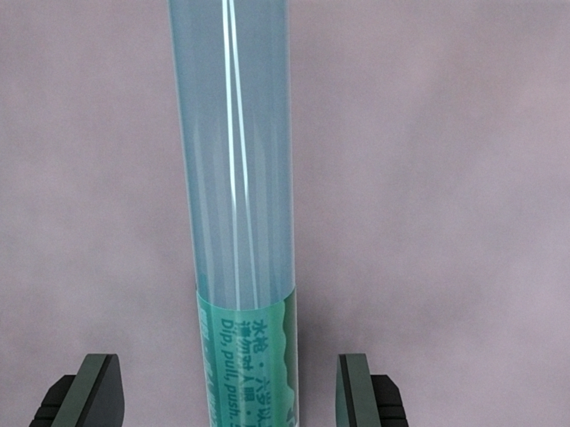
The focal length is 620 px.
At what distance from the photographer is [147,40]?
16.9 centimetres

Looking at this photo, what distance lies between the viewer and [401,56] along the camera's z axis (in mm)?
156

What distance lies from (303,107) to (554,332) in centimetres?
9.6

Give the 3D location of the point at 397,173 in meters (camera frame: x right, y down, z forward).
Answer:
(0.030, -0.011, 0.169)

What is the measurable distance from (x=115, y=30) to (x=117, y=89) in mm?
16

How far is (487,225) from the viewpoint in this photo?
0.169 meters

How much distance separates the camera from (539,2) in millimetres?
144

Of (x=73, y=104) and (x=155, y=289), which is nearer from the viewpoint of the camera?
(x=73, y=104)

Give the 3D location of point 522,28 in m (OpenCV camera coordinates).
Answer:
(0.056, -0.044, 0.147)

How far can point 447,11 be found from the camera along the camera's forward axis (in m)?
0.149

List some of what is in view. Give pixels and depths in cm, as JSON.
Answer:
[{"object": "clear toy tube", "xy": [254, 229], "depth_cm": 14.8}]

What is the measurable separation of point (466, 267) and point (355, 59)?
0.066m

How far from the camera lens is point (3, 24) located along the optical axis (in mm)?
177

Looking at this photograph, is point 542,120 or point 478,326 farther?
point 478,326

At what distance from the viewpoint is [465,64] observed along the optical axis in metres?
0.153

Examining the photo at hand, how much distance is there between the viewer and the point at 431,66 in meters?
0.155

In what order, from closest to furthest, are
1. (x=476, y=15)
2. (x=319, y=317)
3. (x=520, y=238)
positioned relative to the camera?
(x=476, y=15) → (x=520, y=238) → (x=319, y=317)

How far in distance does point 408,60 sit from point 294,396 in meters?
0.099
